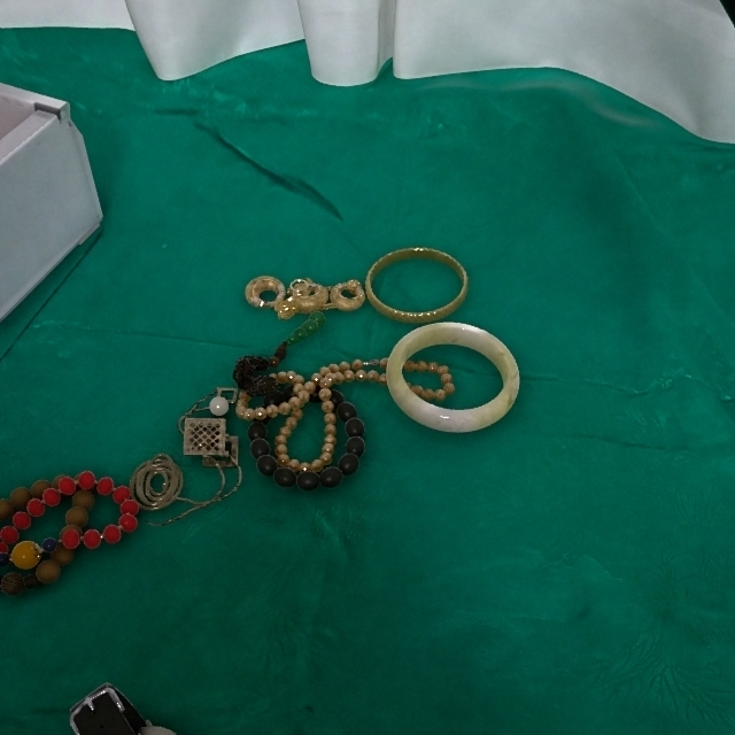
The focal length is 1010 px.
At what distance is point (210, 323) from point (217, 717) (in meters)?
0.270

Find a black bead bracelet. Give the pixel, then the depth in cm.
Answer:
[306,484], 56.2 cm

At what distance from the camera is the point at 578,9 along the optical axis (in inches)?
31.87

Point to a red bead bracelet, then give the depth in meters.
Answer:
(22,558), 0.528 meters

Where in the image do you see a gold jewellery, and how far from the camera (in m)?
(319,296), 0.664 m

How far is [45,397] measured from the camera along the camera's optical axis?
62.4 cm

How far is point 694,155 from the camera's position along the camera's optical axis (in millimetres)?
740

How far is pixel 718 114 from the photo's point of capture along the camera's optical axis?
75.1 cm

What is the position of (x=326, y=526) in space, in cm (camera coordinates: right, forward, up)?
(-2.2, 55.4, -8.7)

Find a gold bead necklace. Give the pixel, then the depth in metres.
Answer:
(301,392), 0.598 metres

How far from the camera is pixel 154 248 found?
0.716 m

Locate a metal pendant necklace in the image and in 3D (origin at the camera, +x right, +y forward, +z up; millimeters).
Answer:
(140, 476), at (-129, 574, -62)

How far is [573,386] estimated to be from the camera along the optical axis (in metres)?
0.609

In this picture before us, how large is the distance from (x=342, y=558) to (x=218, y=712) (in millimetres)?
102

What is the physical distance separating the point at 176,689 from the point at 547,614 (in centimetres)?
18.7

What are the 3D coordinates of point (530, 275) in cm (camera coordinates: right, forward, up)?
(10.9, 67.3, 6.2)

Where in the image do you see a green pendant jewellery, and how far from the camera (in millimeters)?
(270,384), 600 millimeters

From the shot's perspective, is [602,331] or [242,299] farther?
[242,299]

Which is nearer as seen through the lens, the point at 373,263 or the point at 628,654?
the point at 628,654

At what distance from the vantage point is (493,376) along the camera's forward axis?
621 millimetres

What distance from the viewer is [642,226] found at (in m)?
0.675

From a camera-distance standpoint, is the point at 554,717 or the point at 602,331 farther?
the point at 602,331

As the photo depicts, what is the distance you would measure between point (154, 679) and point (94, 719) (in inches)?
3.42
